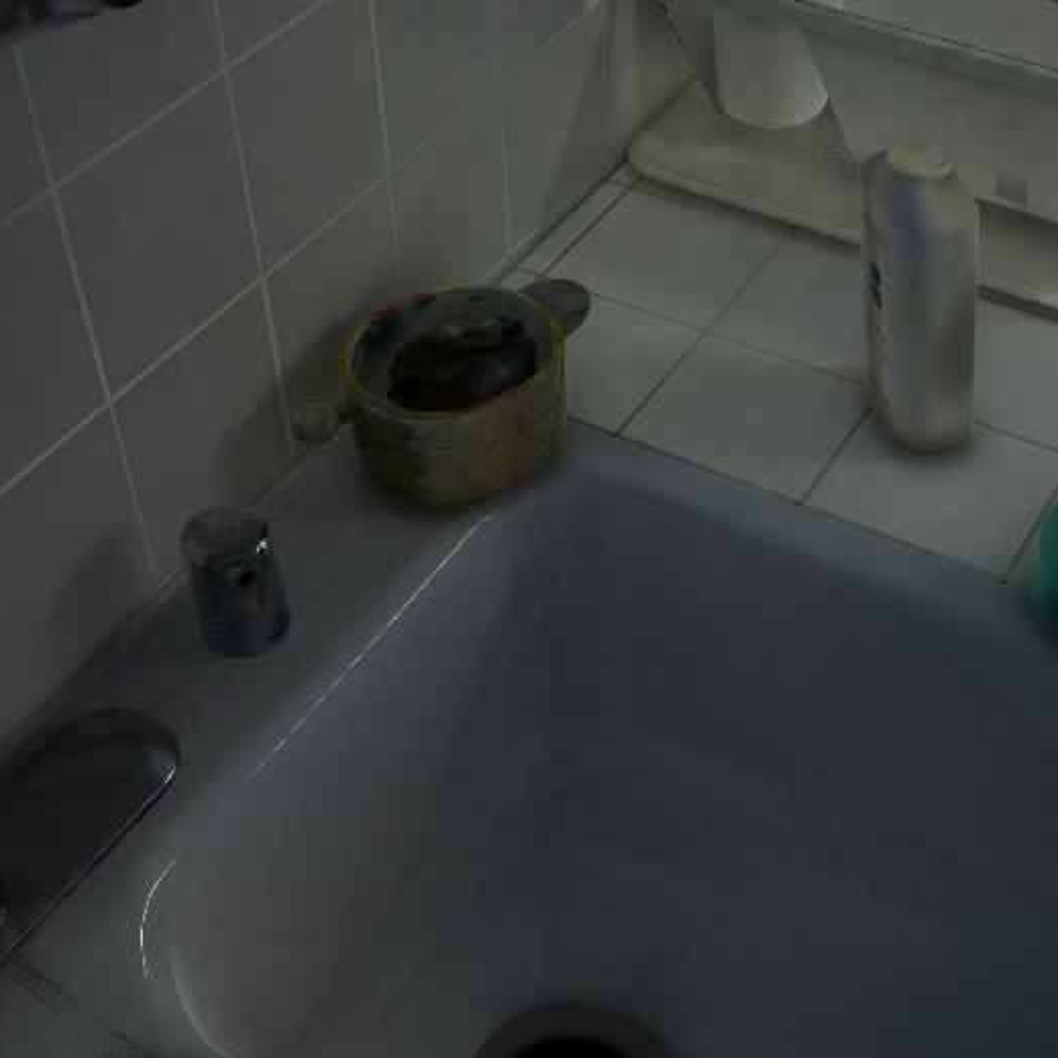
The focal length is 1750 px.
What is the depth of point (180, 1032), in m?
0.729
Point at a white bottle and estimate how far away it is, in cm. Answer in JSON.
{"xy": [928, 394], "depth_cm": 91.5}
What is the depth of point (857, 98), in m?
1.061
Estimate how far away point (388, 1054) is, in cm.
91.6
